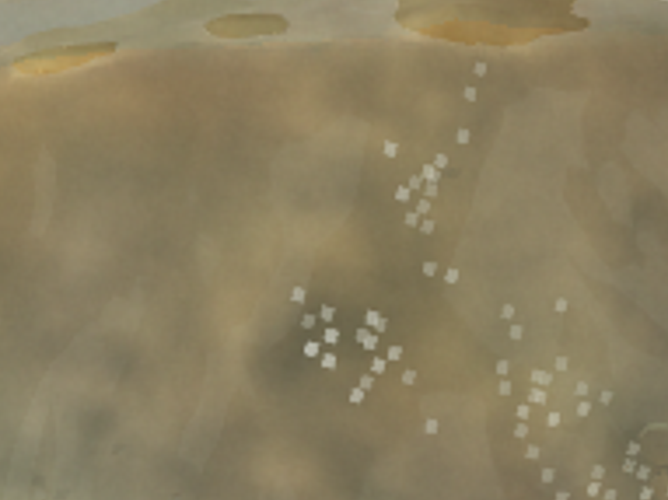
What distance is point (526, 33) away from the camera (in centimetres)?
12.3

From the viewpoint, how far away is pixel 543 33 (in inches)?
4.86

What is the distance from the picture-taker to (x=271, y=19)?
0.414ft

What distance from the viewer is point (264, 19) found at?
12.6 centimetres
